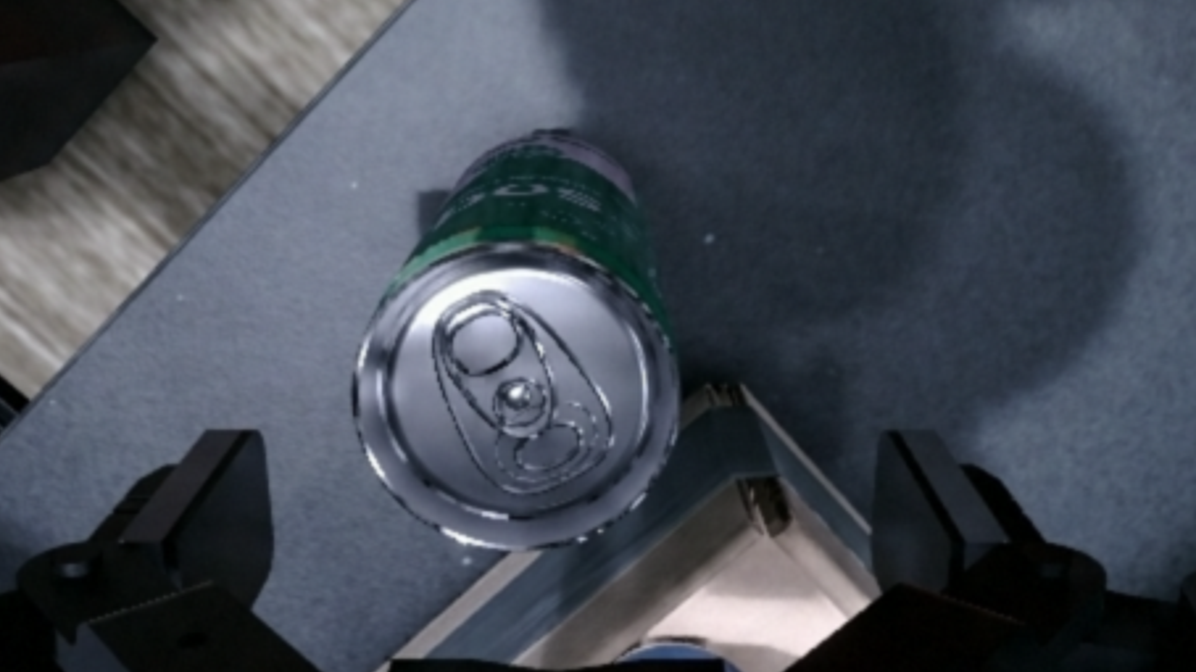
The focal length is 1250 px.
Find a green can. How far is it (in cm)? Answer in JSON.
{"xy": [538, 241], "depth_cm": 18.9}
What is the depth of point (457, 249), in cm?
18.9
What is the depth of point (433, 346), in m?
0.197
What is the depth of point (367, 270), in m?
0.326
